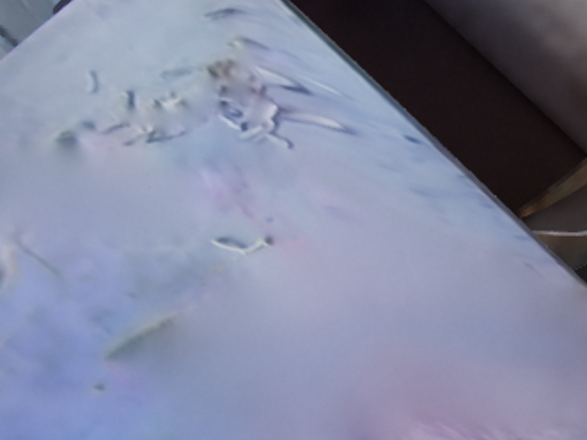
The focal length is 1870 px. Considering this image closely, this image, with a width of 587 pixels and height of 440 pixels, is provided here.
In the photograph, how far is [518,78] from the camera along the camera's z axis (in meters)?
1.774

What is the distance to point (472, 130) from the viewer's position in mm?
1758

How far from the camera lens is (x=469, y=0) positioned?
5.748 feet

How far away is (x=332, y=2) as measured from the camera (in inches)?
70.31

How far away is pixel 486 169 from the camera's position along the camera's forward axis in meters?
1.745

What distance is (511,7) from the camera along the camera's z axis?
1710 mm

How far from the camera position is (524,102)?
1781mm

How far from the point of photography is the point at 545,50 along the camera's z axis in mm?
1713

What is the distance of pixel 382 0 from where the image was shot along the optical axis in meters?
1.796
